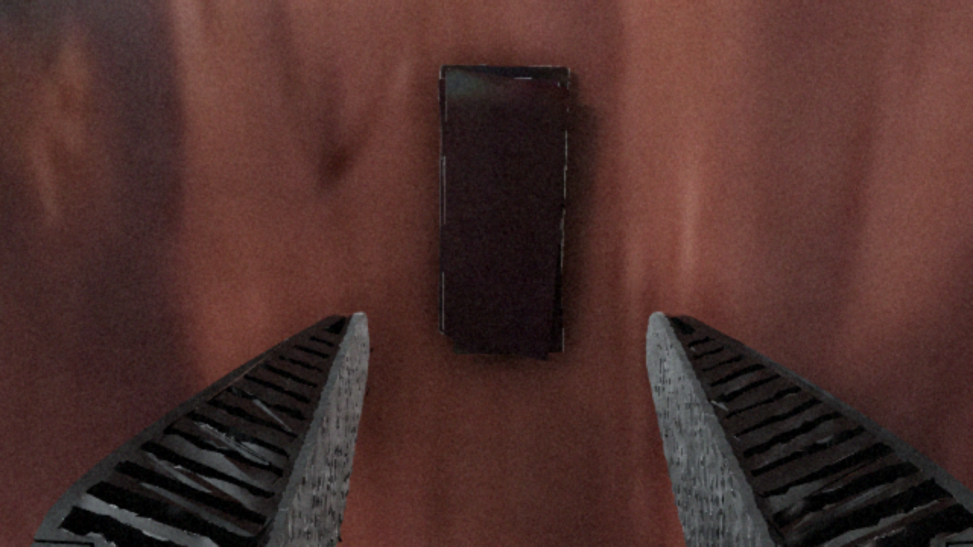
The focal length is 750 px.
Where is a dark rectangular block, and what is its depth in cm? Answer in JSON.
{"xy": [499, 245], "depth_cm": 15.0}
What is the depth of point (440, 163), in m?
0.152
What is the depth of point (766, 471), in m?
0.090
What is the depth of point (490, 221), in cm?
14.9
